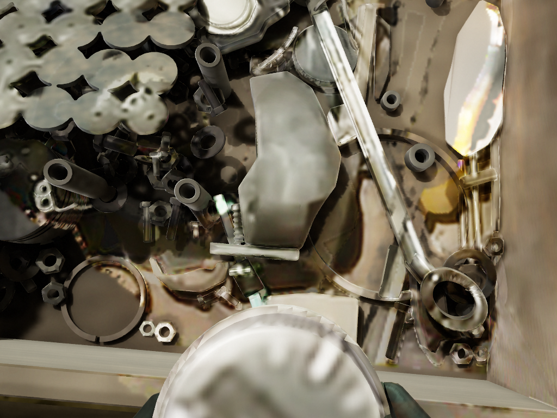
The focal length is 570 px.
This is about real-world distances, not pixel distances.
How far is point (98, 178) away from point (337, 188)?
0.407 ft

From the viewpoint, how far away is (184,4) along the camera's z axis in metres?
0.28

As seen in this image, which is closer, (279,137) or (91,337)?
(279,137)

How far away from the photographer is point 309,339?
3.38 inches

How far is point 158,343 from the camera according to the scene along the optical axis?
0.30 meters

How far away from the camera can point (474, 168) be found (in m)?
0.30

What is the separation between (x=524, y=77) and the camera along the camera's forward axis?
283 mm

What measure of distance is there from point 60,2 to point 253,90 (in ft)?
0.34

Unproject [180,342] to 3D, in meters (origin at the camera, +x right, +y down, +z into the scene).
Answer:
(-0.051, 0.070, 0.297)

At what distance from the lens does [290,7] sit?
0.33 meters

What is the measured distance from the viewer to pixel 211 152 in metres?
0.28

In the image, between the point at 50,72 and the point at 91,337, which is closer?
the point at 50,72

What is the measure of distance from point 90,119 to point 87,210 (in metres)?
0.07

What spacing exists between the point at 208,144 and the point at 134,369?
0.435ft

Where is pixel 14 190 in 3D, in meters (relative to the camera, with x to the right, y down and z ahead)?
(-0.126, -0.009, 0.273)

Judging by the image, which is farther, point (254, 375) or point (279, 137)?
point (279, 137)

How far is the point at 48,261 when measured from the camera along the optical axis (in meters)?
0.30
